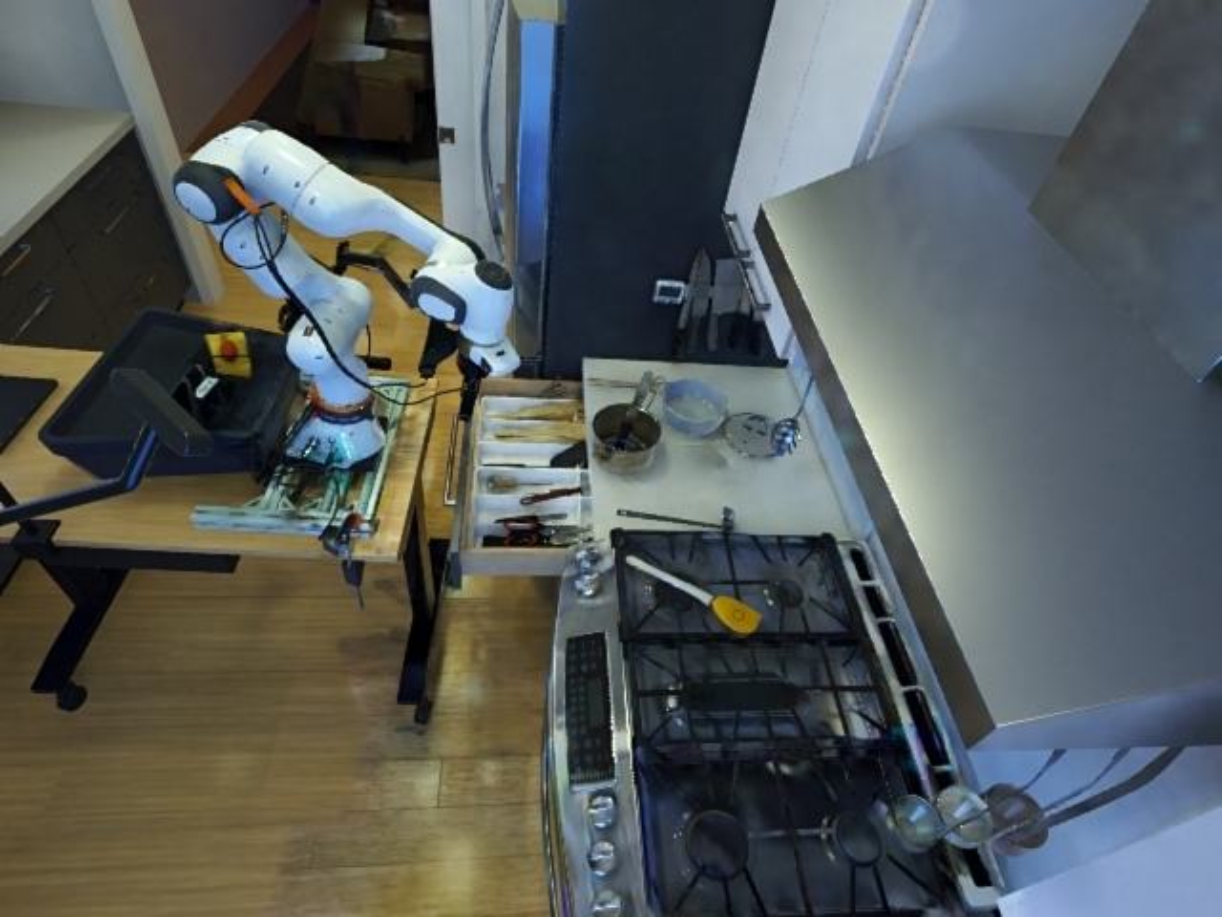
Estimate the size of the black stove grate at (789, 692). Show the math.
Real size ≈ 50.8 cm
Edge pixels: (630, 698), (887, 689)
Size in the image = √((887 - 630)² + (698 - 689)²) = 257 px
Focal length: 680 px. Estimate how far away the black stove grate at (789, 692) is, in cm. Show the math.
Distance = focal length × real size / size in the image = 680 × 50.8 / 257 = 134.4 cm
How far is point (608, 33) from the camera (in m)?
1.406
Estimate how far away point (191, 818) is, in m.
1.885
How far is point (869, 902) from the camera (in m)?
1.126
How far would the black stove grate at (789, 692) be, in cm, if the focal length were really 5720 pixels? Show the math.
Distance = focal length × real size / size in the image = 5720 × 50.8 / 257 = 1130.6 cm
